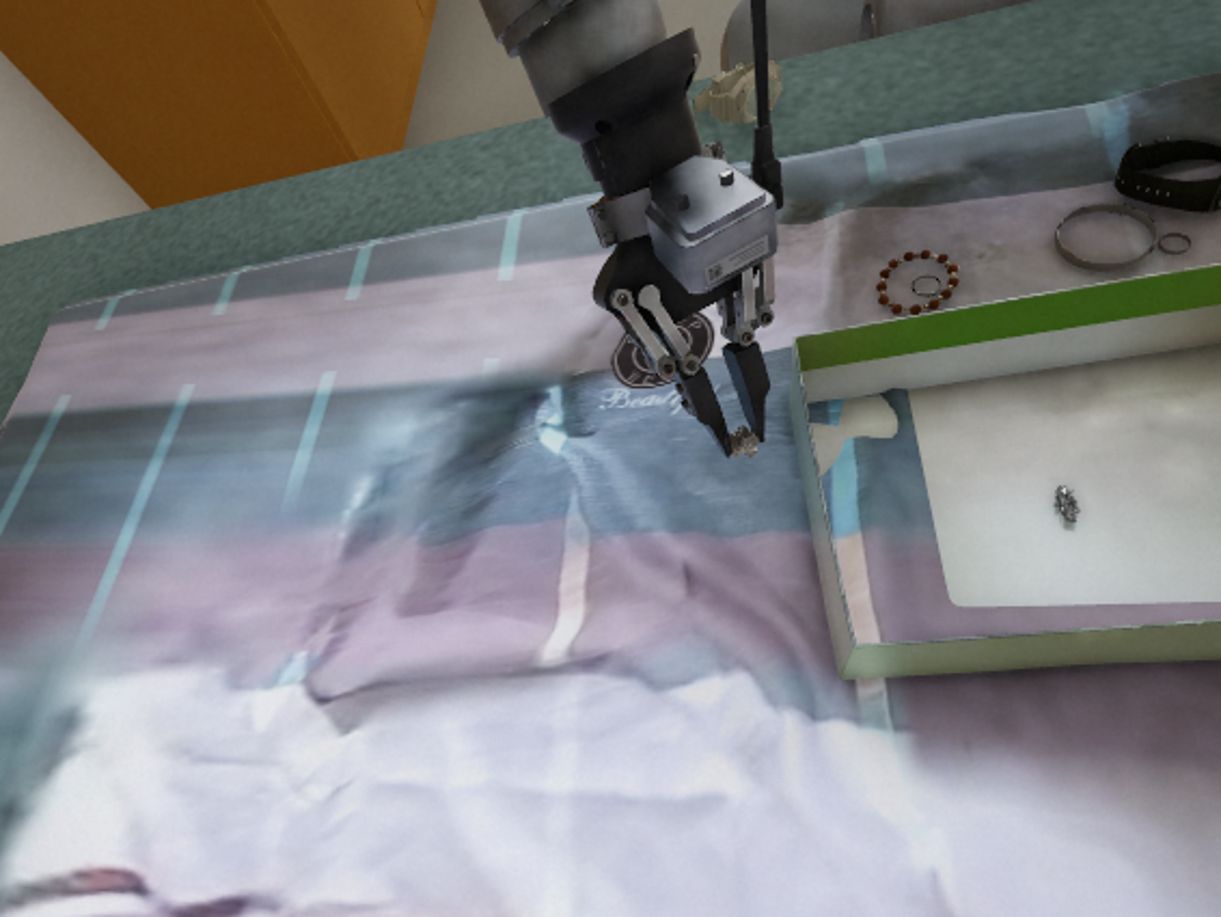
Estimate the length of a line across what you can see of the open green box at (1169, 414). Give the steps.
Actual size ~ 21.4 cm
Edge pixels: (1146, 276), (1210, 660)
Size in the image = sqrt((1210 - 1146)**2 + (660 - 276)**2) = 389 px
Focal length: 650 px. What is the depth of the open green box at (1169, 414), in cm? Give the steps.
Distance = focal length * actual size / size in the image = 650 * 21.4 / 389 = 35.8 cm
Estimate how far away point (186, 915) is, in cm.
41.8
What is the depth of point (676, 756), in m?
0.380
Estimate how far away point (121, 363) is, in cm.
69.0
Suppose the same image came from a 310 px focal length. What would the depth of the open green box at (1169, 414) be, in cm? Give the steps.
Distance = focal length * actual size / size in the image = 310 * 21.4 / 389 = 17.1 cm
